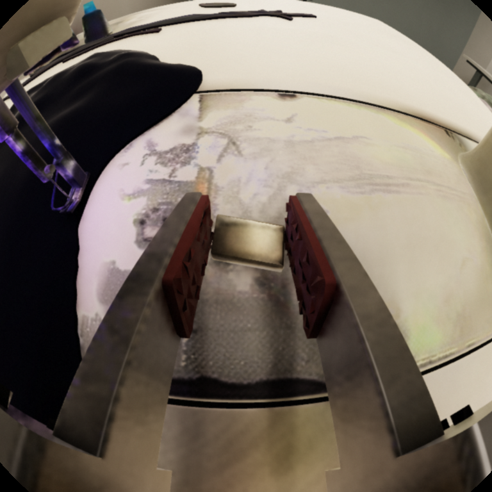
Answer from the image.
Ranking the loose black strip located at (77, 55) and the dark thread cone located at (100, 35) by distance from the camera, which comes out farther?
dark thread cone
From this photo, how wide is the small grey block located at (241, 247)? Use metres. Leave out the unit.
0.015
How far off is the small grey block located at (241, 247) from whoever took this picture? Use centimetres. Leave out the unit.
7.1
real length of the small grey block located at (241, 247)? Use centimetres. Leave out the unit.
2.3
